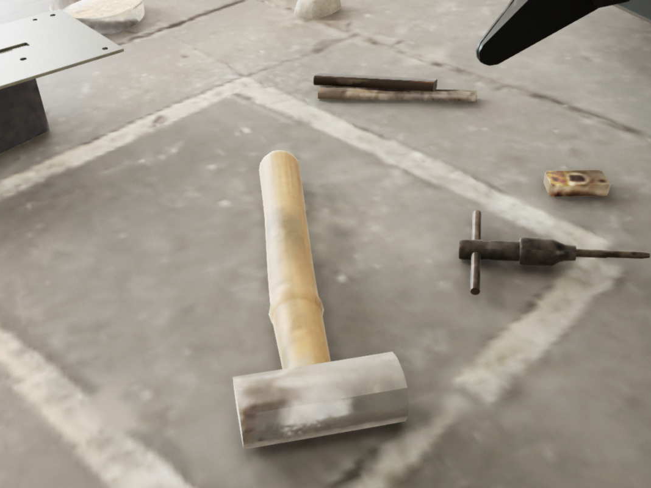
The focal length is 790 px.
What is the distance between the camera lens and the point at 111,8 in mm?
791

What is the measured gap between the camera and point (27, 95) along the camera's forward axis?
59.2 centimetres

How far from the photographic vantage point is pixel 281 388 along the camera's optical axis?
1.166 feet

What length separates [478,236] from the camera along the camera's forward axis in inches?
19.04

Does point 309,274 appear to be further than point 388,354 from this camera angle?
Yes

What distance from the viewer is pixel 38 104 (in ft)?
1.977

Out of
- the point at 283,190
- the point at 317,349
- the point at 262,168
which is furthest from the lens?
the point at 262,168

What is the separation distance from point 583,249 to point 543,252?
0.024m

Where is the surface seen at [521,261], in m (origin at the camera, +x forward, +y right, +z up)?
(0.466, 0.115, -0.010)

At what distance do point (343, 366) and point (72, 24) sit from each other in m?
0.404

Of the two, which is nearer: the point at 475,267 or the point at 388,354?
the point at 388,354

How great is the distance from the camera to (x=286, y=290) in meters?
0.417

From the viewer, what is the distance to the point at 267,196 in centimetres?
50.2

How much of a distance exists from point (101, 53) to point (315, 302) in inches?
11.21

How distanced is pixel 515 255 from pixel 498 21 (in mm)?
287

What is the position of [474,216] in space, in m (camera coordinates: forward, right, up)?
(0.502, 0.094, 0.017)

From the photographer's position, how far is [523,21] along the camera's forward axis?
0.194 meters
